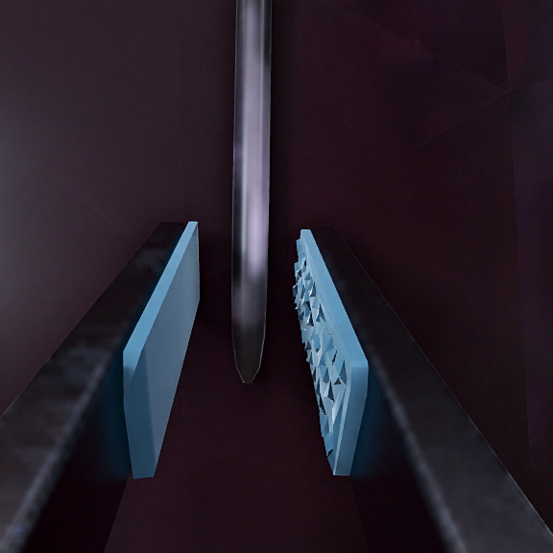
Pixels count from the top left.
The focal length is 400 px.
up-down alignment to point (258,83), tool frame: 40 mm up.
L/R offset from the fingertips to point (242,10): 1 mm left.
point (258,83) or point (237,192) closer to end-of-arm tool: Point (237,192).
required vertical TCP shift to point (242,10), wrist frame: 56 mm up.
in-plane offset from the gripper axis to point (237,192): 2 mm left, 16 mm up.
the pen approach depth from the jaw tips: 24 mm.
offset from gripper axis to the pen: 3 mm right, 54 mm up.
